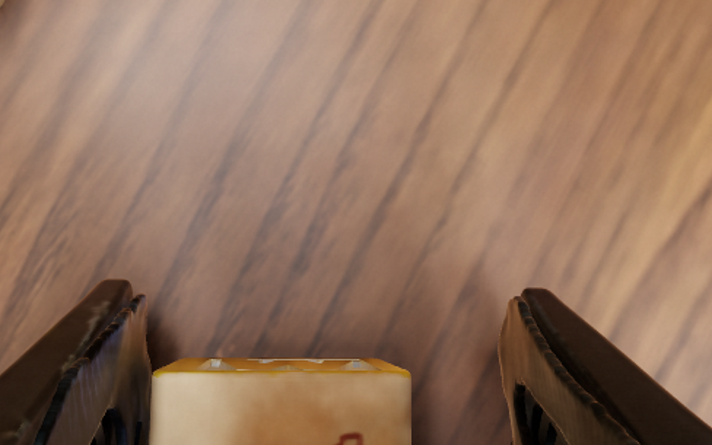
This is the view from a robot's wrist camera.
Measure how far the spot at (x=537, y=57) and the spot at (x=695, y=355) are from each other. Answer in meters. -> roughly 0.053 m
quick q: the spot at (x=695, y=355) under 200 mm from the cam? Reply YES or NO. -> YES
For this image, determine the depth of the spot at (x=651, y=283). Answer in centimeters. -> Around 12.6 cm.
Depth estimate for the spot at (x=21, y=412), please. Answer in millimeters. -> Maybe 67 mm.
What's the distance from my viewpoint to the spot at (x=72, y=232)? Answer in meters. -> Close to 0.118 m.
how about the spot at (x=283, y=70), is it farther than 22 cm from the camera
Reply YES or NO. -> NO
